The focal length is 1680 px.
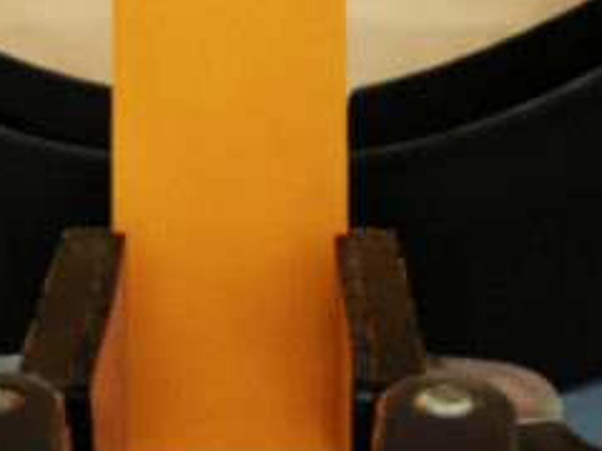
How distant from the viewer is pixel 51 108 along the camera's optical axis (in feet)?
0.843

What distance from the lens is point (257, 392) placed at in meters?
0.178

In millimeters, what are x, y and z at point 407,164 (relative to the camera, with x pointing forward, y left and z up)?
(188, -12, 7)

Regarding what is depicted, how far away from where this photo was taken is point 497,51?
0.258 metres

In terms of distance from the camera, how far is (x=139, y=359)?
0.177 meters

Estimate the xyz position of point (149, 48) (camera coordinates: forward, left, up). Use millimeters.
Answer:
(179, 16, 19)

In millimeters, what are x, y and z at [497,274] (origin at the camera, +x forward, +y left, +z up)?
(191, -22, -6)

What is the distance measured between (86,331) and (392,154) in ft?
0.160

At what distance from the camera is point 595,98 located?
18.9 cm

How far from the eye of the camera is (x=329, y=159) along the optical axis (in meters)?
0.178

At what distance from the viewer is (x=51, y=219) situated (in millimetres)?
187

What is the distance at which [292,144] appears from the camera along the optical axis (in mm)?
178

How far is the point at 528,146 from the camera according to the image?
188 mm
